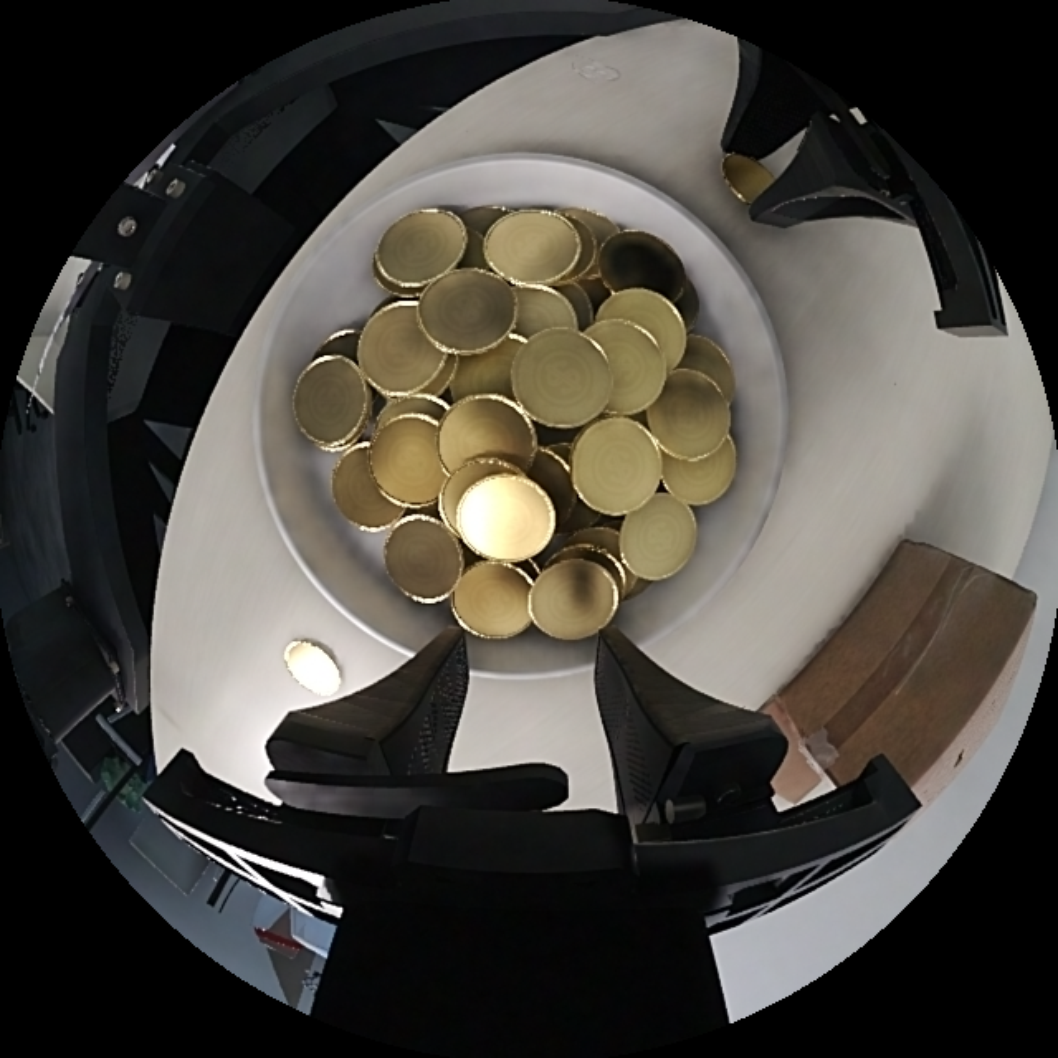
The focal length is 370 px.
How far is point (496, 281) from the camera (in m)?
0.105
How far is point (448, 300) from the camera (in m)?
0.103
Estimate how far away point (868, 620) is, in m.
0.137
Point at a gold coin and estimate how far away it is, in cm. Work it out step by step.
Location: (556, 604)
Endpoints: (529, 599), (617, 599)
Size in pixels = 617 − 529 = 88 px
True size ≈ 3.3 cm
Distance = focal length × true size / size in pixels = 370 × 3.3 / 88 = 13.9 cm
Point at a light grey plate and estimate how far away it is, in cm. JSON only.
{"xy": [293, 476], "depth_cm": 12.2}
